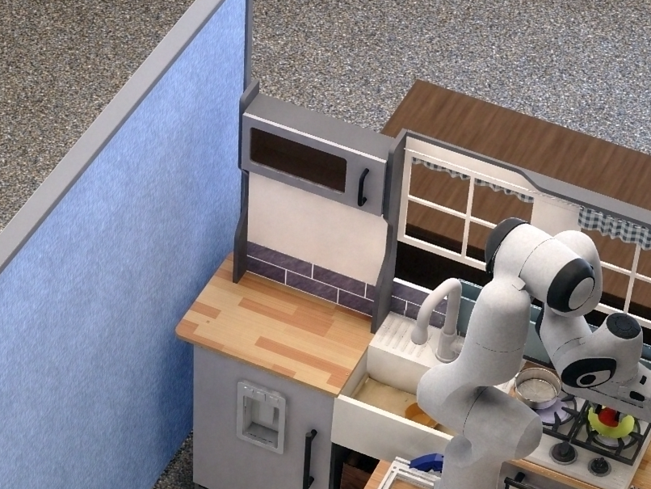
What's the depth to the fridge door at x=244, y=457? Give it in metres. A rough figure will do. Answer: 5.0 m
The tap spout at x=422, y=339 — depth? Give it in metres. A rough figure will do. Answer: 4.6 m
The microwave door at x=271, y=149 is how far from the camera? Give it in metres. A rough figure will do. Answer: 4.6 m
Guess how far the silver pot at x=546, y=383 is from the lens. Give it in metres. A rough figure will do. Answer: 4.7 m
What is the distance between the microwave door at x=271, y=149 and point x=338, y=397, measured point to point? Give it in metres. A rough figure will do. Answer: 0.5 m
For this image, is the camera closer to point x=563, y=284 or not, when compared with point x=313, y=241? Reply YES or NO. Answer: YES
Find the distance between point x=9, y=448 and the camera. Give it in metres. A rough figure will do. Answer: 4.2 m
what's the real distance the tap spout at x=422, y=339 to the fridge door at x=244, y=457
Give it in metres. A rough figure will do. Answer: 0.6 m
